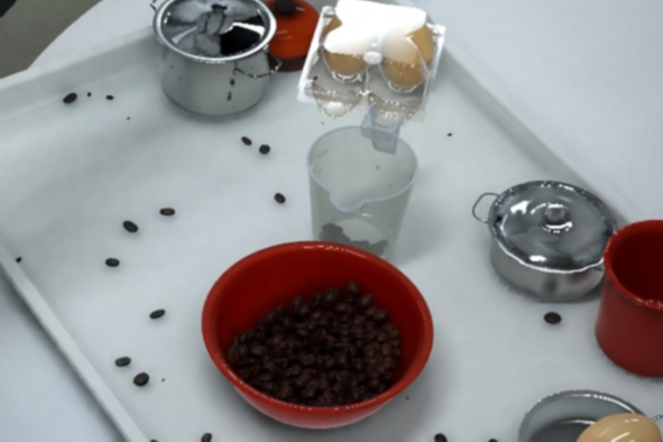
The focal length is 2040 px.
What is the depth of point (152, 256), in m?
1.552
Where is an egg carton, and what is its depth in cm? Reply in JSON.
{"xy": [343, 63], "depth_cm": 162.8}
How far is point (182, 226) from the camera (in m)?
1.578
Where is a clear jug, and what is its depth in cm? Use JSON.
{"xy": [344, 189], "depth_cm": 158.1}
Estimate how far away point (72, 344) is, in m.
1.448
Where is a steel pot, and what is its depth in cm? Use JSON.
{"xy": [213, 94], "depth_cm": 164.7}
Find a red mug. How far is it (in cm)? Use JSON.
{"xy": [645, 279], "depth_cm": 152.3}
